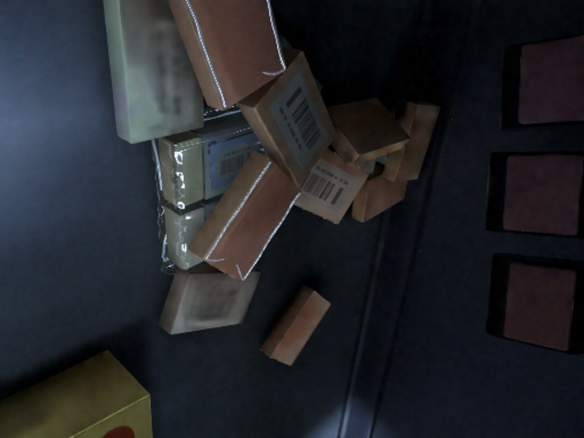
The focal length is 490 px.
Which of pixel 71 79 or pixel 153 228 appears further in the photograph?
pixel 153 228

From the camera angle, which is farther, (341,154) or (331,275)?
(331,275)

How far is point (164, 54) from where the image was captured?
136 mm

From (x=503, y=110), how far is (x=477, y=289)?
0.484 ft

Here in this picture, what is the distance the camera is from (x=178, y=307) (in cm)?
18.3

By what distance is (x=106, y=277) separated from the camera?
16.4cm

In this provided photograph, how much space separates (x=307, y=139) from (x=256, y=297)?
8.9 centimetres

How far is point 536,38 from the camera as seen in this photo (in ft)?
0.72

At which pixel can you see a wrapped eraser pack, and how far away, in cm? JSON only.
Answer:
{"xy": [183, 195], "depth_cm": 15.6}

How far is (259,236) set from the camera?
18.0 cm

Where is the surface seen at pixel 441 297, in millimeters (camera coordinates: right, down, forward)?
(91, 48, 297)

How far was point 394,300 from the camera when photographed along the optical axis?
1.065 feet

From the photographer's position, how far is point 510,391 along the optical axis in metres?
0.28

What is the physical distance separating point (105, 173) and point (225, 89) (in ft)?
0.15

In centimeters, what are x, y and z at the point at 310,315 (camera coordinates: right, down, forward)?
(1.0, 5.2, 26.1)

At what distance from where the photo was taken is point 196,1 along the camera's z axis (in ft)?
0.41

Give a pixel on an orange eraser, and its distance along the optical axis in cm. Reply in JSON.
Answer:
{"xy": [265, 196], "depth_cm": 17.3}

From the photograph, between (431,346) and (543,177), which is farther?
(431,346)

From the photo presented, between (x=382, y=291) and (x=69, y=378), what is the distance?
0.705 feet
